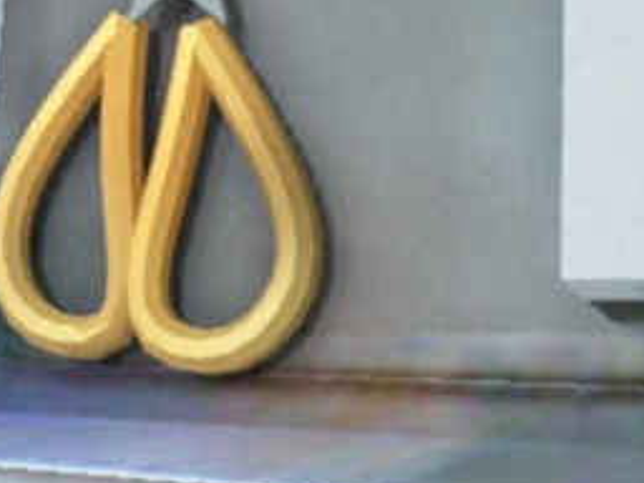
The spot at (220,122): less than 110 mm from camera?

Nope

Are the camera and the yellow handled scissors near (109,71) separated by more than 100 mm?

Yep

Distance of the spot at (76,355) from the lens in mm? Just the number.

236

How far is the spot at (459,288) from where the picture was taken in mm? Just the number.

218

What's the distance from my viewpoint to the spot at (275,333) in mm? Just the number.

221

distance from camera to the spot at (594,391) in mm? Just the number.

205

